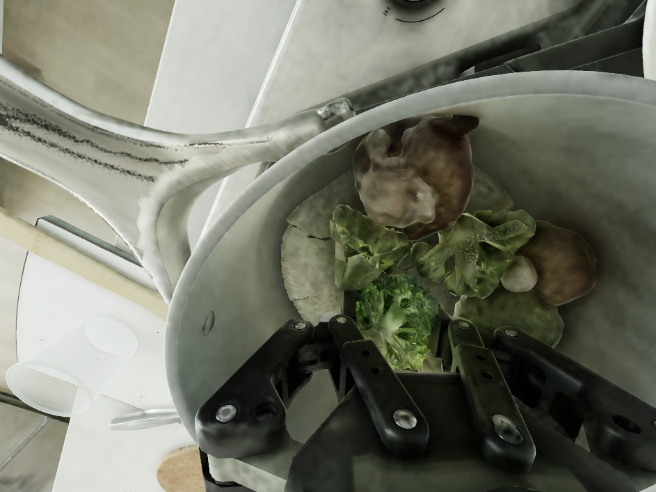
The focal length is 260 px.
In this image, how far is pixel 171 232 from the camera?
0.083 meters

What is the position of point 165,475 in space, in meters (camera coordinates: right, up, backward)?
(-0.248, -0.354, -0.403)

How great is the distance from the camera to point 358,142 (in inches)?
5.65

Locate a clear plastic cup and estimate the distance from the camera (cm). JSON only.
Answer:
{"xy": [70, 383], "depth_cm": 26.4}

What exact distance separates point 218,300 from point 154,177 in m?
0.058

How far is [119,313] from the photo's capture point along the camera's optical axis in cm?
27.4

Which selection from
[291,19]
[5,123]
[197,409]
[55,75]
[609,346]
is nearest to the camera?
[5,123]

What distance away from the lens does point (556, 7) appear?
0.495 ft

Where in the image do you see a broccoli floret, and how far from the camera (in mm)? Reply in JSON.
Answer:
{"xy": [477, 243], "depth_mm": 131}

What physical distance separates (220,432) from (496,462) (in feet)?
0.225

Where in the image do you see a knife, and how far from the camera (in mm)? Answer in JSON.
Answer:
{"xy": [156, 414], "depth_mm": 329}

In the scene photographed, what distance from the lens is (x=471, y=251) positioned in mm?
132

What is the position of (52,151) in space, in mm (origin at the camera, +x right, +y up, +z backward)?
(-68, 23, -67)

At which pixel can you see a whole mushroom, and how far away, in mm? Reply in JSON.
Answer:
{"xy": [535, 266], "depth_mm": 136}

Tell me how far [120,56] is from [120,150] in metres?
1.353

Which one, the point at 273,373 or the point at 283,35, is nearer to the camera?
the point at 273,373

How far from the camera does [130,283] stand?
0.250 meters

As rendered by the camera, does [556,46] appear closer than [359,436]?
No

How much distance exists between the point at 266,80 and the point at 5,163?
5.615 feet

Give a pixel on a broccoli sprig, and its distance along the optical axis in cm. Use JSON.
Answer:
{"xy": [391, 252], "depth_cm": 15.0}

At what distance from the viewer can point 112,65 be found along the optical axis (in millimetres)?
1016

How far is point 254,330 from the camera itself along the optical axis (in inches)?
6.28

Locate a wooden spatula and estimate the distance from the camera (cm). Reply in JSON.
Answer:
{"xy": [11, 229], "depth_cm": 23.0}
